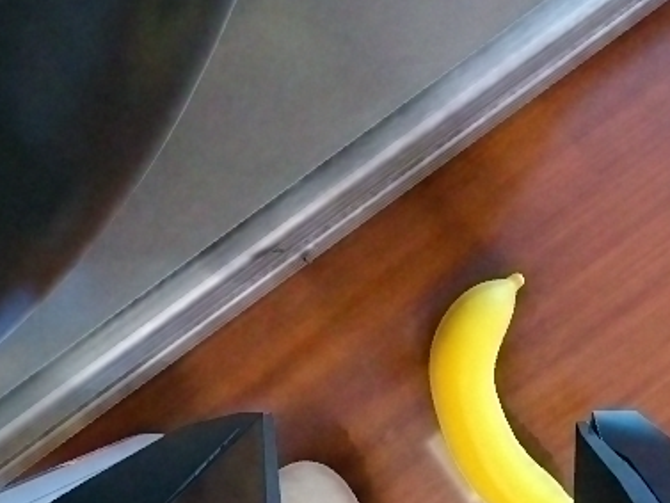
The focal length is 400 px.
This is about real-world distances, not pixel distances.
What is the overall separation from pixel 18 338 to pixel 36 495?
44 millimetres

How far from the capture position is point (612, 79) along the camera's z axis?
13.5 centimetres

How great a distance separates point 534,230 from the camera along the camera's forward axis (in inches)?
5.35

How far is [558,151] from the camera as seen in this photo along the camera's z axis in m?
0.137

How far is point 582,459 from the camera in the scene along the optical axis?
50mm

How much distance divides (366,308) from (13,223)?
0.119 meters

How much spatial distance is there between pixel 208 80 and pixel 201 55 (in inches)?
1.57

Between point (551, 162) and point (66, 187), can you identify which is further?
point (551, 162)

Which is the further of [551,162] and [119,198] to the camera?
[551,162]

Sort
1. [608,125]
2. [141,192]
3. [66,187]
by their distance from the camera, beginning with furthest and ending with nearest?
[608,125] → [141,192] → [66,187]

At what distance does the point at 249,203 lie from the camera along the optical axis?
0.384 feet

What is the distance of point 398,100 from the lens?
0.111m

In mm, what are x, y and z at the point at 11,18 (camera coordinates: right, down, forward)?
(-17, -13, 30)

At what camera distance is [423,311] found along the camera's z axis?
14.5 centimetres

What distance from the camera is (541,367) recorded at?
0.420 feet

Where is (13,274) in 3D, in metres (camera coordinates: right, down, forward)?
(-0.028, 0.003, 0.049)
